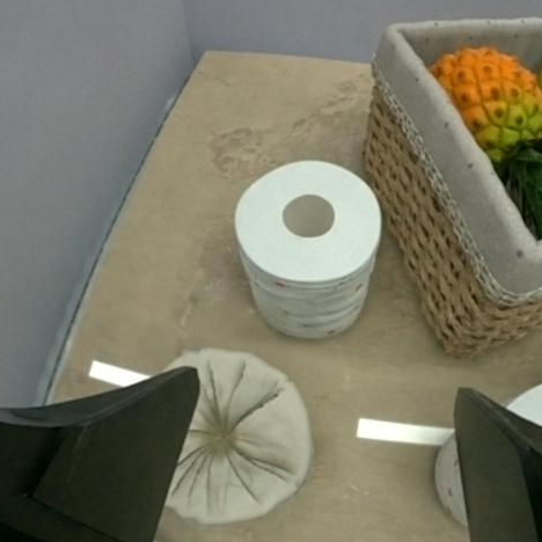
[INFO] range offset the point at <226, 191> behind the point at <341, 316>: 12.8 centimeters
[INFO] range offset the point at <192, 284> behind the white toilet paper roll located at <302, 228>: 6.7 centimeters
[INFO] range offset the point at <182, 131> behind the point at <470, 38>: 19.2 centimeters
